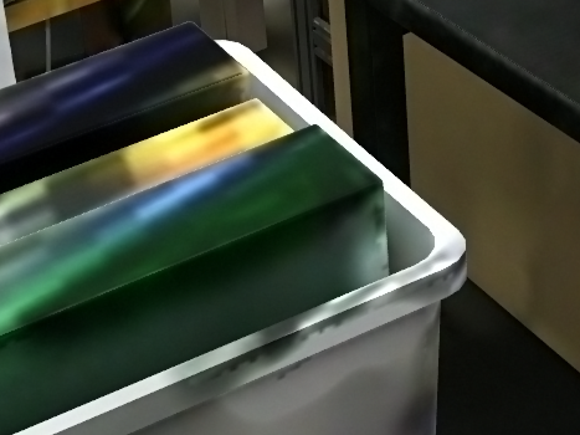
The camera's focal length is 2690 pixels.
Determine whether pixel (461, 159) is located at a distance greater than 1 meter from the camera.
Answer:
Yes
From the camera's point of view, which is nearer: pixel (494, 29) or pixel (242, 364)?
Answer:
pixel (242, 364)
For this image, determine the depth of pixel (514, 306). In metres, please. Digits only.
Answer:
2.92
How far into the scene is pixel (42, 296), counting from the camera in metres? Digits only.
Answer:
1.39
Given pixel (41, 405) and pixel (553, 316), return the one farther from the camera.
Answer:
pixel (553, 316)
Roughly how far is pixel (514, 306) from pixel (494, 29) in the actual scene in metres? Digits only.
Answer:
0.93
